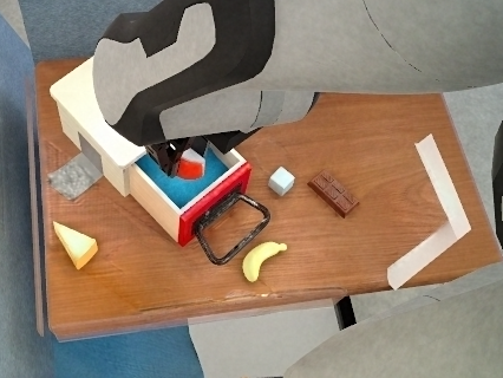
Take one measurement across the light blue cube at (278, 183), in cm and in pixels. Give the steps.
True size: about 3.1 cm
Edge pixels: (272, 190), (289, 173)
Size in pixels = sqrt((289 - 272)^2 + (190 - 173)^2) = 24 px
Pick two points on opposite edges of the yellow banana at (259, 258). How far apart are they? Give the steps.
True size: about 5.7 cm
Edge pixels: (244, 274), (275, 243)
Size in pixels = sqrt((275 - 244)^2 + (274 - 243)^2) = 44 px
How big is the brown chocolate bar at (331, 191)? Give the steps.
True size: about 6.8 cm
Edge pixels: (315, 176), (353, 211)
Size in pixels = sqrt((353 - 315)^2 + (211 - 176)^2) = 52 px
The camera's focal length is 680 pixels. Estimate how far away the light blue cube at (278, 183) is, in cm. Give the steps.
Distance from the camera = focal length * true size / size in pixels = 680 * 3.1 / 24 = 87.8 cm
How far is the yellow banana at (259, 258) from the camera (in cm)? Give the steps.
Distance from the camera = focal length * true size / size in pixels = 680 * 5.7 / 44 = 88.1 cm
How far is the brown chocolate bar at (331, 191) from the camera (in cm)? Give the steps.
Distance from the camera = focal length * true size / size in pixels = 680 * 6.8 / 52 = 88.9 cm
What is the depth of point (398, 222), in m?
0.910
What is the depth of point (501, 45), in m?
0.242
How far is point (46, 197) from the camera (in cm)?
89.4
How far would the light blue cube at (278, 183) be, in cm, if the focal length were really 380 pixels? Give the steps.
Distance from the camera = focal length * true size / size in pixels = 380 * 3.1 / 24 = 49.1 cm
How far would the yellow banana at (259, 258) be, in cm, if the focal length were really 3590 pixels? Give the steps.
Distance from the camera = focal length * true size / size in pixels = 3590 * 5.7 / 44 = 465.1 cm
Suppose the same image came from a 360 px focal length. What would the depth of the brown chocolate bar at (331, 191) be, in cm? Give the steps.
Distance from the camera = focal length * true size / size in pixels = 360 * 6.8 / 52 = 47.1 cm
